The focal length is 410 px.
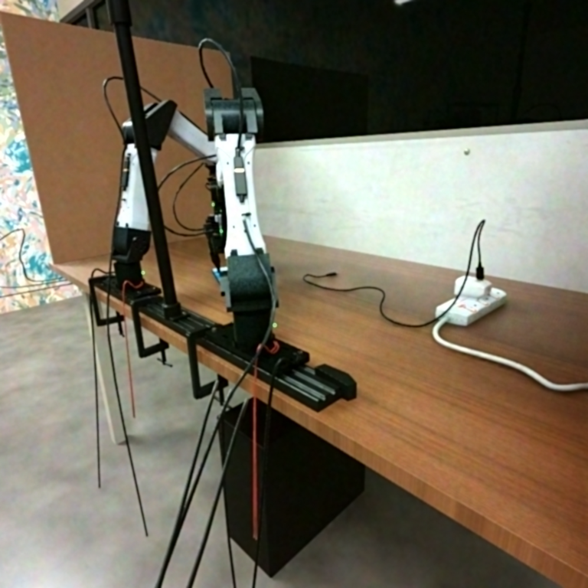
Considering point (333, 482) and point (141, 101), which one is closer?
point (141, 101)

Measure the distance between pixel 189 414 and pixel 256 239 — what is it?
136.5 cm

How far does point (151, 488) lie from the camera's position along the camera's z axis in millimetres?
1403

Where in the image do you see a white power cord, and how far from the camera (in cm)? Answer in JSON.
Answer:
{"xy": [586, 386], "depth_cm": 58.4}

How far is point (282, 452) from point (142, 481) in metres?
0.710

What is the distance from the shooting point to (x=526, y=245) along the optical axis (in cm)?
104.7

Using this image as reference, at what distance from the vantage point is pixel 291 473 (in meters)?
1.052

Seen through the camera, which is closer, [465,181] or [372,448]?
[372,448]

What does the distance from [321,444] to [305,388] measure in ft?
1.994

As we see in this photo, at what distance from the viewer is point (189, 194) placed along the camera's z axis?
1.695 metres

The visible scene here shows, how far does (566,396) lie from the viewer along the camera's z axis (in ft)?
1.877

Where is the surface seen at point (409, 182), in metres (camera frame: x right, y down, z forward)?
(0.349, -0.336, 1.239)

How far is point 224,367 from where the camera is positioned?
68.7 cm

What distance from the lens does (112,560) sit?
3.781 feet

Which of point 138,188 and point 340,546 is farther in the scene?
point 340,546

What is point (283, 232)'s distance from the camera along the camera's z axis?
1705mm

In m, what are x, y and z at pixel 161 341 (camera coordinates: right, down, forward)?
(-0.310, 0.111, 0.966)

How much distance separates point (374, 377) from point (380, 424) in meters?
0.116
